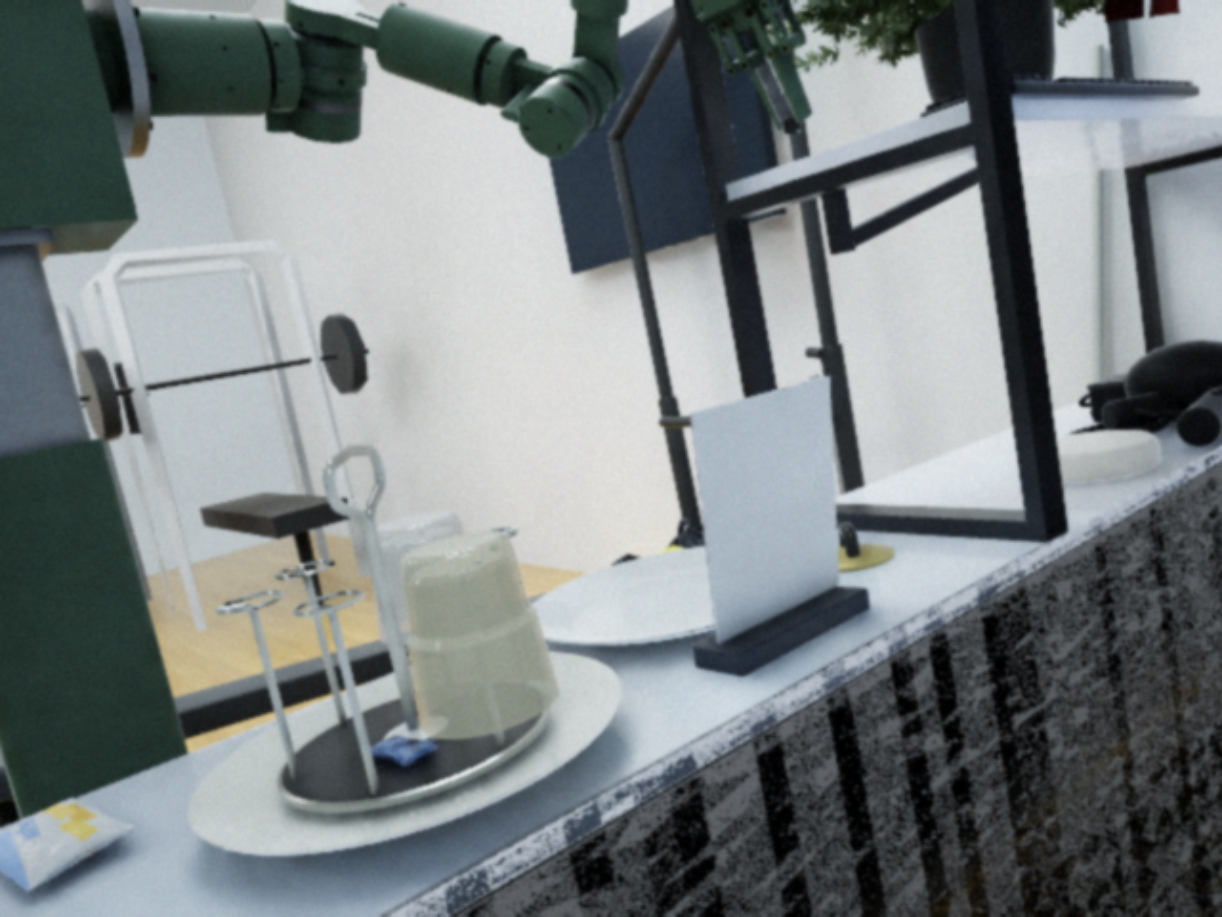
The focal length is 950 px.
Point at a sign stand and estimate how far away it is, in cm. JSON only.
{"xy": [785, 572], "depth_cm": 75.5}
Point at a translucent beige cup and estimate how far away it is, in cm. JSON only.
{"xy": [457, 577], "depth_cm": 54.0}
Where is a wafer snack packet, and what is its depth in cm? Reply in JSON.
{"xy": [65, 831], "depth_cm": 60.3}
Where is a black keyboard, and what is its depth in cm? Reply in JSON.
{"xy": [1165, 94], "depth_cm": 104.6}
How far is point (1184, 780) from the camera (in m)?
1.52
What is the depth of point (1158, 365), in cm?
129.2
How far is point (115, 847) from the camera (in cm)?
60.8
